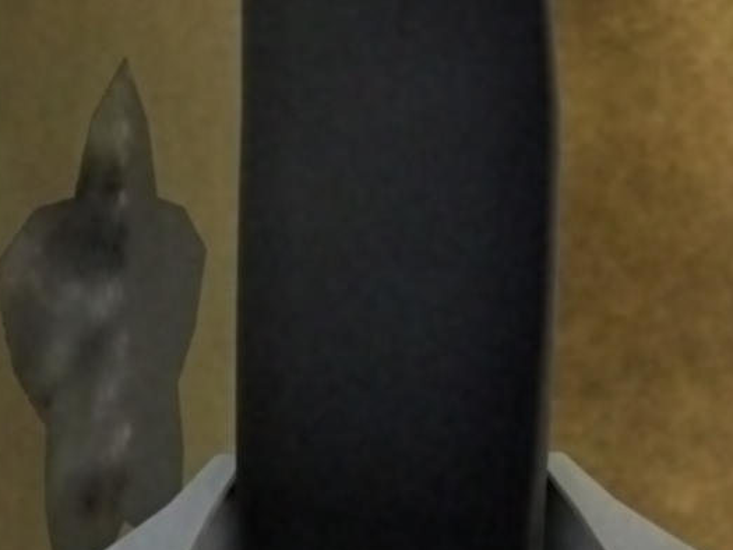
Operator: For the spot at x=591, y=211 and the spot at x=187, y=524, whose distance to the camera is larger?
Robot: The spot at x=591, y=211
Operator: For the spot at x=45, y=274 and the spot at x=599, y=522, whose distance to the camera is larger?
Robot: The spot at x=45, y=274
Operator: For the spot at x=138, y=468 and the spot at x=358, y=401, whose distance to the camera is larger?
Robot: The spot at x=138, y=468
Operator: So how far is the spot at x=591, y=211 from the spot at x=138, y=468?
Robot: 147 millimetres
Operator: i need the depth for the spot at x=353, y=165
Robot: 71 millimetres
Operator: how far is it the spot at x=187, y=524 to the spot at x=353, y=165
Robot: 39 millimetres
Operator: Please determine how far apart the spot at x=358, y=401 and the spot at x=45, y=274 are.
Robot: 75 millimetres
